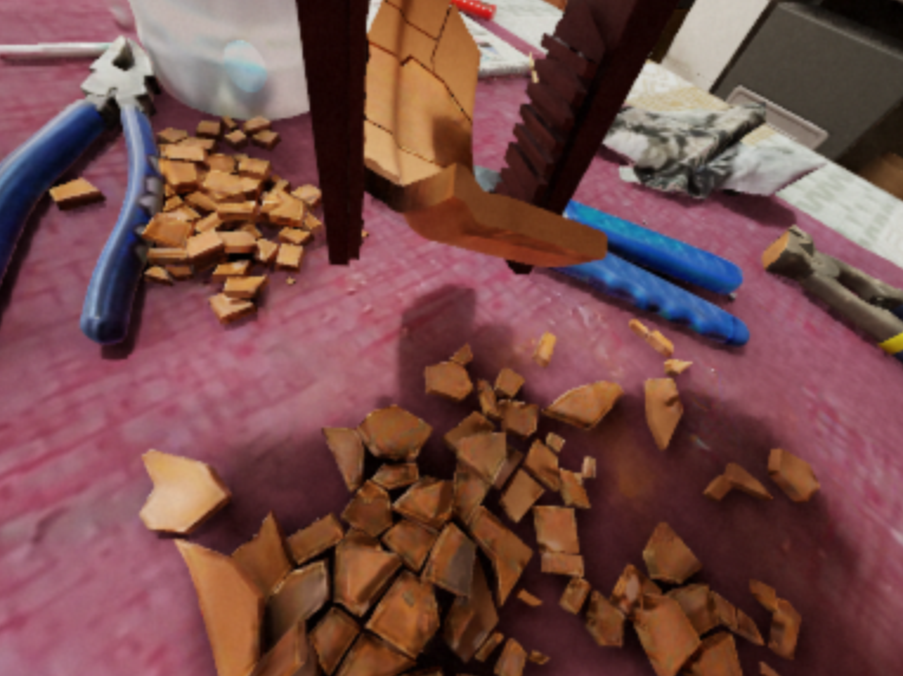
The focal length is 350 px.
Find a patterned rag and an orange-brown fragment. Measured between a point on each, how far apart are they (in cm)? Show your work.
Patterned rag: pixel (717, 154), depth ≈ 27.9 cm
Orange-brown fragment: pixel (218, 185), depth ≈ 16.0 cm
Gap across the image ≈ 32.1 cm
Depth gap = 27.9 − 16.0 = 11.9 cm
Total distance = √(gap across the image² + depth gap²) = √(32.1² + 11.9²) = 34.2 cm
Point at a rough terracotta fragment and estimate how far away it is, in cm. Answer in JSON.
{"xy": [507, 551], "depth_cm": 10.6}
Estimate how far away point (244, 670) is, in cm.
8.0
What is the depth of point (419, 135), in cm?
9.9
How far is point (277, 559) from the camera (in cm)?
9.4
